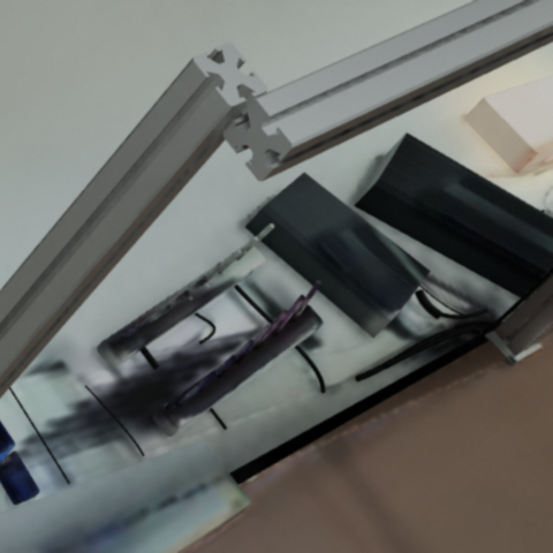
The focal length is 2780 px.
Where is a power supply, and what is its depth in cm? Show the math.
Pixel: (376, 270)
Edge pixels: (275, 195), (403, 306)
Span in the image = sqrt((403 - 275)**2 + (306 - 195)**2) = 169 px
Actual span ~ 21.7 cm
Distance from the camera = focal length * actual span / span in the image = 2780 * 21.7 / 169 = 357.0 cm
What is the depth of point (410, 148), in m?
3.744
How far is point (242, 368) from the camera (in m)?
3.386
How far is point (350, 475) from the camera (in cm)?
339.4
